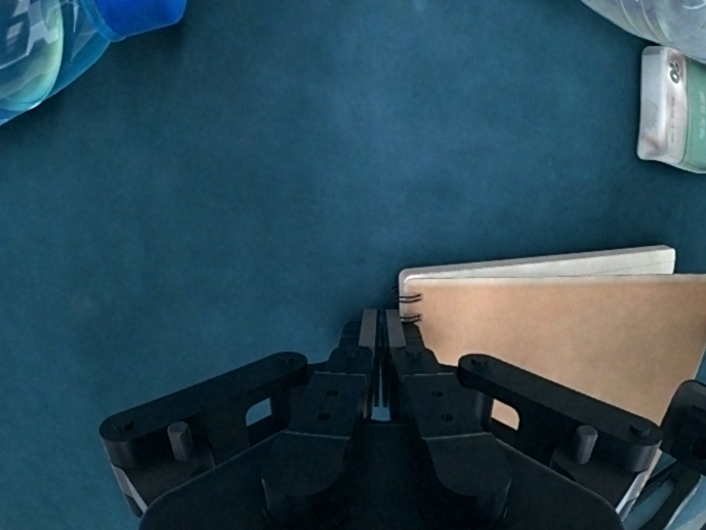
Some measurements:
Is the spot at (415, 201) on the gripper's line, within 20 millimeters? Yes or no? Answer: no
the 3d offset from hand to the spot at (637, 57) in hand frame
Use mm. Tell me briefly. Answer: Estimate: 122 millimeters to the right, 126 millimeters up and 23 millimeters forward.
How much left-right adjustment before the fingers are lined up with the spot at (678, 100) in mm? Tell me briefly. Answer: Roughly 136 millimeters to the right.
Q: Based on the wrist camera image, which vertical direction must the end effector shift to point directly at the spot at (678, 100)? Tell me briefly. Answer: Shift up, then it points at the spot at (678, 100).
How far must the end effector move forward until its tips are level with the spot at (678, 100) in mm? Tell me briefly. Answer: About 9 millimeters.
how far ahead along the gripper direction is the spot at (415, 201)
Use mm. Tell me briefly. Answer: 9 millimeters.
